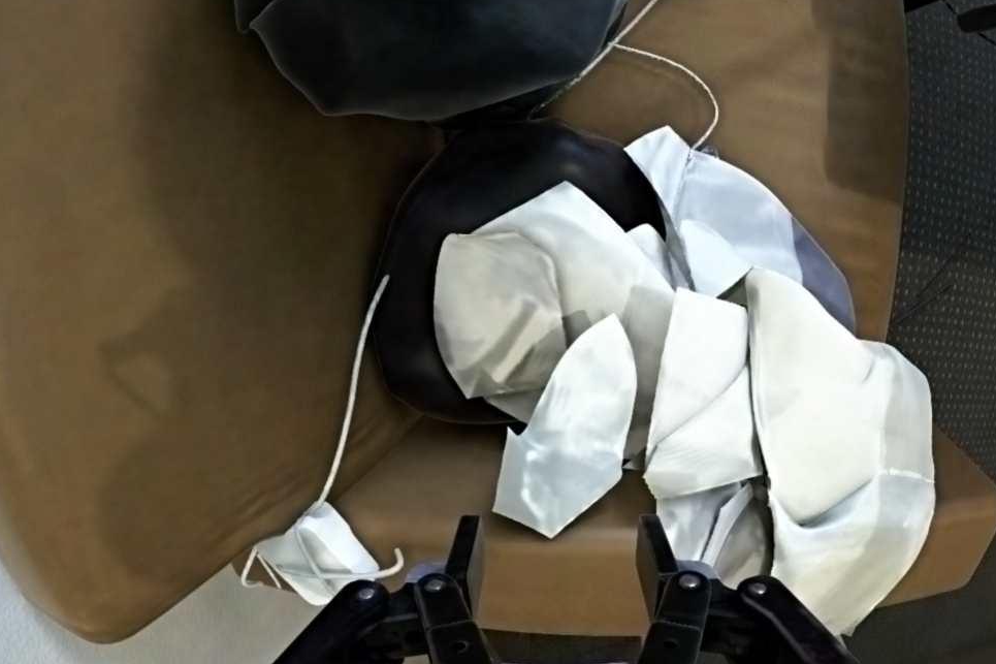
Need to align with the spot at x=354, y=103: what's my horizontal and vertical correction (millimetres)? Answer in JSON. Positive means right and up. Answer: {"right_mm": -106, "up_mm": 181}
how far left or right do the fingers have to go to be in line with the white cable seen at x=319, y=501
(in millimetres) Answer in JSON. Positive means right. Answer: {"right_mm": -154}
wrist cam says up or down from the gripper axis for the spot at x=362, y=75? Answer in JSON. Answer: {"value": "up"}
